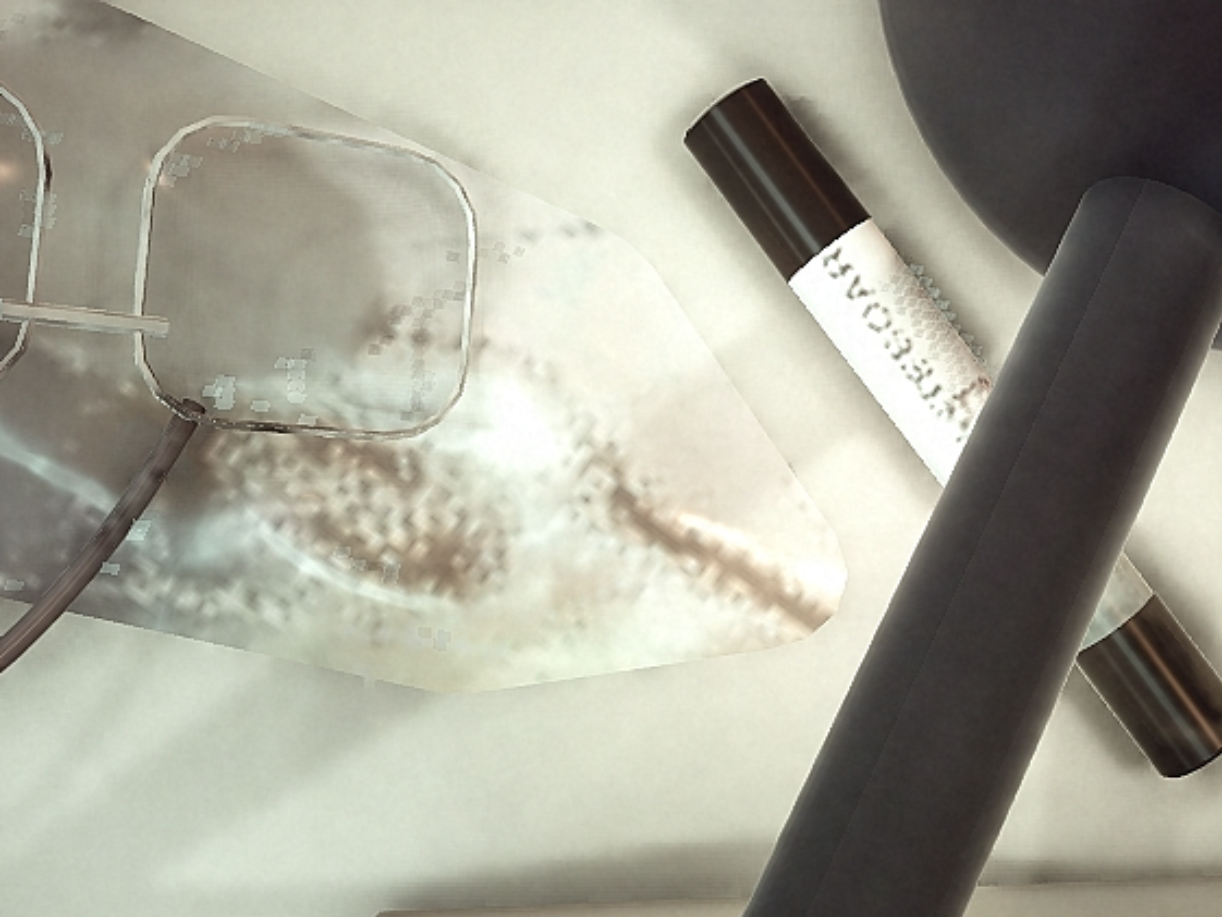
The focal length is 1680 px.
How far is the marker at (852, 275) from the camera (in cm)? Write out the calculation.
True size ≈ 1.7 cm
Opposite edges: (809, 309), (891, 246)
Apparent size = sqrt((891 - 809)^2 + (309 - 246)^2) = 103 px
Depth = focal length * true size / apparent size = 1680 * 1.7 / 103 = 27.7 cm
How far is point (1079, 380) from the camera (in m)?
0.196
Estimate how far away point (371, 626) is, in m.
0.278
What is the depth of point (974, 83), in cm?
25.5
